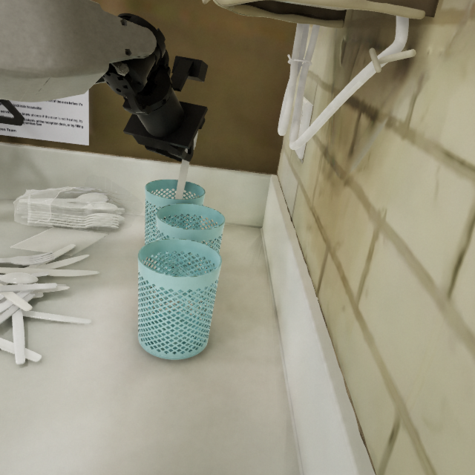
What's the grasp width for the blue cup near column 162, row 336?
[A] 4.1 centimeters
[B] 2.0 centimeters
[C] 8.4 centimeters
Answer: C
What does the blue cup near column 162, row 336 measure lengthwise?
[A] 13.8 centimeters
[B] 9.7 centimeters
[C] 19.5 centimeters
[D] 27.7 centimeters
Answer: A
